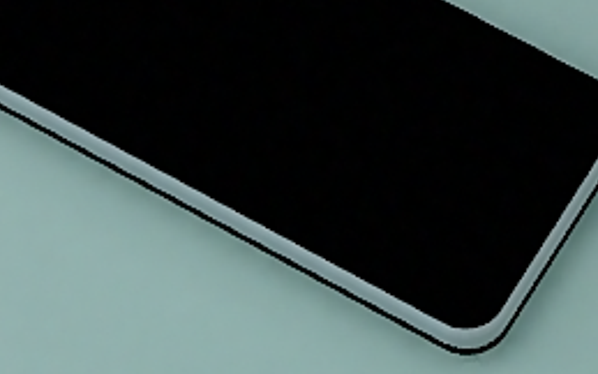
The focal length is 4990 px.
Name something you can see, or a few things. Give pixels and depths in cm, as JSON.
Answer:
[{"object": "black phone", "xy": [370, 109], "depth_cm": 111.2}]

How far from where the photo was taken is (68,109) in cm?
111.5

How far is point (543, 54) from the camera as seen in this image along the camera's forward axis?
111.6 centimetres

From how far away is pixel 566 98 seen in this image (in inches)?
43.75

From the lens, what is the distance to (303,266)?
3.626 ft

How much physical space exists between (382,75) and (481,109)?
0.078ft

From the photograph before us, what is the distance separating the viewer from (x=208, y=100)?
1.115 meters

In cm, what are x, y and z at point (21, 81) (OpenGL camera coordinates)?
(-6.2, 2.4, -111.9)

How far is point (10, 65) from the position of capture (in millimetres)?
1120

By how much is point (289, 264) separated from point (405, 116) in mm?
42

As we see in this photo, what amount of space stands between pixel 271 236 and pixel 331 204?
0.049 feet

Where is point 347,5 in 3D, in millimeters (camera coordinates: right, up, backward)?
(11, 41, -1123)

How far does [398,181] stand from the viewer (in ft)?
3.623

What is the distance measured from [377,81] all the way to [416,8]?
0.067ft

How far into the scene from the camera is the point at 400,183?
1.104 metres
